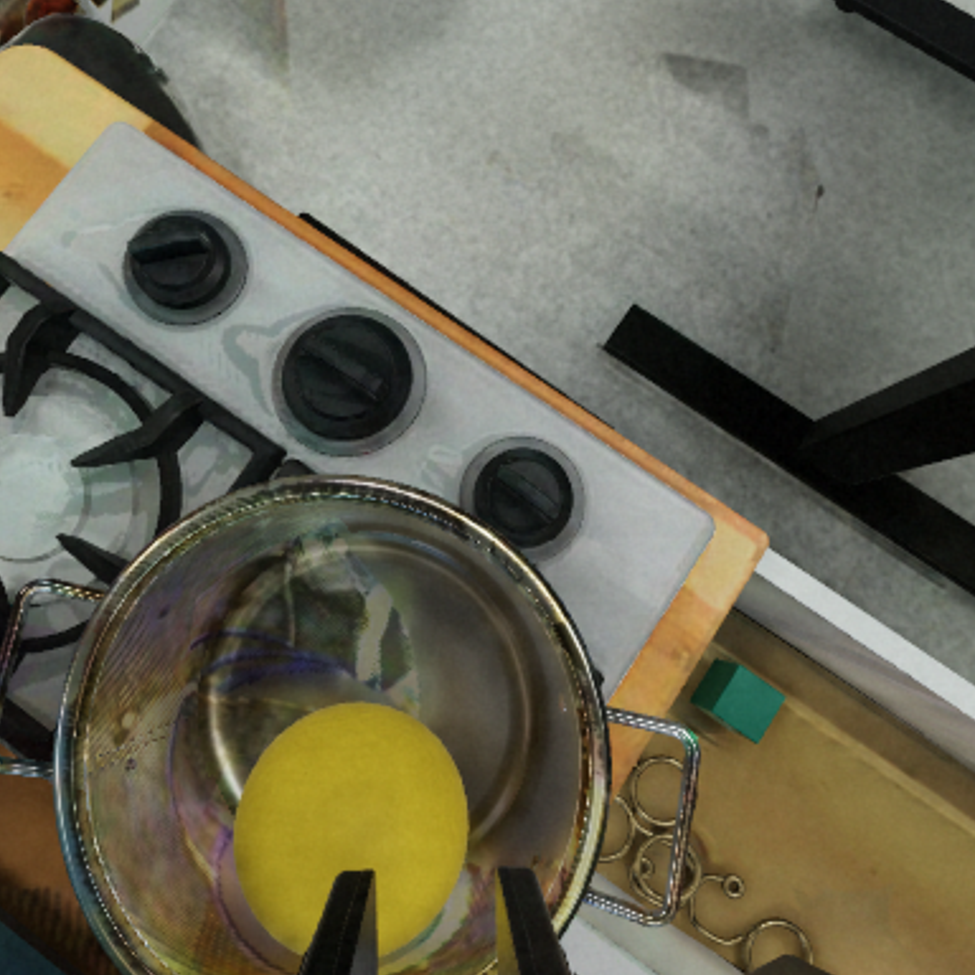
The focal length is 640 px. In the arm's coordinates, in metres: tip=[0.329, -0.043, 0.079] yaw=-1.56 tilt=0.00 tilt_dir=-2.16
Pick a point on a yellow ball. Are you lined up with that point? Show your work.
Yellow ball: pixel (338, 821)
Going straight down, the gripper lands at: (439, 822)
Error right in the image ≈ -0.023 m
Error up in the image ≈ 0.004 m
Image right, in the arm's axes = (cos(yaw), sin(yaw)) = (cos(-1.56), sin(-1.56)) = (0.011, -1.000)
Image up, in the arm's axes = (-sin(yaw), cos(yaw)) = (1.000, 0.011)
Move = error right × image right + error up × image up = -0.023 × (0.011, -1.000) + 0.004 × (1.000, 0.011) = (0.004, 0.023) m
Goal = tip + move = (0.329, -0.043) + (0.004, 0.023) = (0.333, -0.020) m
Distance to move = √(0.004² + 0.023²) = 0.023 m
Lined up (within 0.02 m)? 0.023 ≥ 0.02, so no
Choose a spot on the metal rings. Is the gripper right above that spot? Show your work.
Metal rings: pixel (651, 836)
Going straight down, the gripper lands at: (439, 822)
Error right in the image ≈ 0.103 m
Error up in the image ≈ -0.068 m
Image right, in the arm's axes = (cos(yaw), sin(yaw)) = (cos(-1.56), sin(-1.56)) = (0.011, -1.000)
Image up, in the arm's axes = (-sin(yaw), cos(yaw)) = (1.000, 0.011)
Move = error right × image right + error up × image up = 0.103 × (0.011, -1.000) + (-0.068) × (1.000, 0.011) = (-0.067, -0.104) m
Goal = tip + move = (0.329, -0.043) + (-0.067, -0.104) = (0.262, -0.147) m
Distance to move = √((-0.067)² + (-0.104)²) = 0.124 m
Lined up (within 0.02 m)? 0.124 ≥ 0.02, so no
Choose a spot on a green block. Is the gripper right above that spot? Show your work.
Green block: pixel (727, 694)
Going straight down, the gripper lands at: (439, 822)
Error right in the image ≈ 0.135 m
Error up in the image ≈ 0.006 m
Image right, in the arm's axes = (cos(yaw), sin(yaw)) = (cos(-1.56), sin(-1.56)) = (0.011, -1.000)
Image up, in the arm's axes = (-sin(yaw), cos(yaw)) = (1.000, 0.011)
Move = error right × image right + error up × image up = 0.135 × (0.011, -1.000) + 0.006 × (1.000, 0.011) = (0.007, -0.135) m
Goal = tip + move = (0.329, -0.043) + (0.007, -0.135) = (0.336, -0.178) m
Distance to move = √(0.007² + (-0.135)²) = 0.135 m
Lined up (within 0.02 m)? 0.135 ≥ 0.02, so no
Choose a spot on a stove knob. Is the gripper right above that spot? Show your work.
Stove knob: pixel (194, 275)
Going straight down, the gripper lands at: (439, 822)
Error right in the image ≈ -0.093 m
Error up in the image ≈ 0.171 m
Image right, in the arm's axes = (cos(yaw), sin(yaw)) = (cos(-1.56), sin(-1.56)) = (0.011, -1.000)
Image up, in the arm's axes = (-sin(yaw), cos(yaw)) = (1.000, 0.011)
Move = error right × image right + error up × image up = -0.093 × (0.011, -1.000) + 0.171 × (1.000, 0.011) = (0.170, 0.095) m
Goal = tip + move = (0.329, -0.043) + (0.170, 0.095) = (0.499, 0.052) m
Distance to move = √(0.170² + 0.095²) = 0.195 m
Lined up (within 0.02 m)? 0.195 ≥ 0.02, so no
